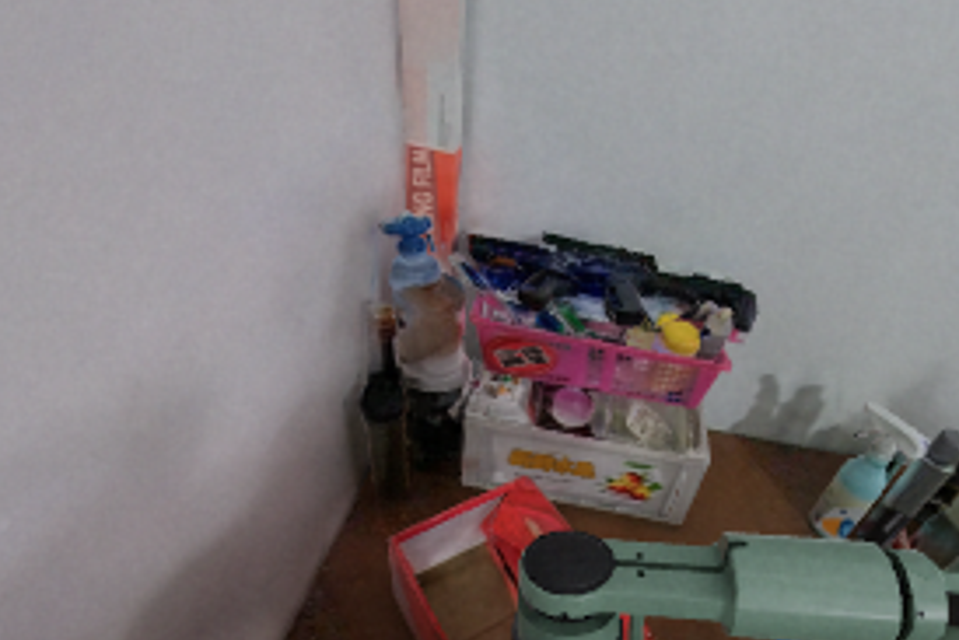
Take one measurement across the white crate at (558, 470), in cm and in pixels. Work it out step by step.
Real size: about 35.3 cm
Opposite edges: (462, 453), (709, 464)
Size in the image = sqrt((709 - 462)^2 + (464 - 453)^2) = 247 px
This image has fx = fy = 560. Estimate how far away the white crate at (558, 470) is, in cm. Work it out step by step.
Depth = focal length * real size / size in the image = 560 * 35.3 / 247 = 80.0 cm
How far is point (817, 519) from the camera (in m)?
0.859
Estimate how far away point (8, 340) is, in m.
0.278
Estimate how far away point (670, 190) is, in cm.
78.5
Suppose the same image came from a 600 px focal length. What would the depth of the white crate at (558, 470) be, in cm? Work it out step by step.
Depth = focal length * real size / size in the image = 600 * 35.3 / 247 = 85.7 cm
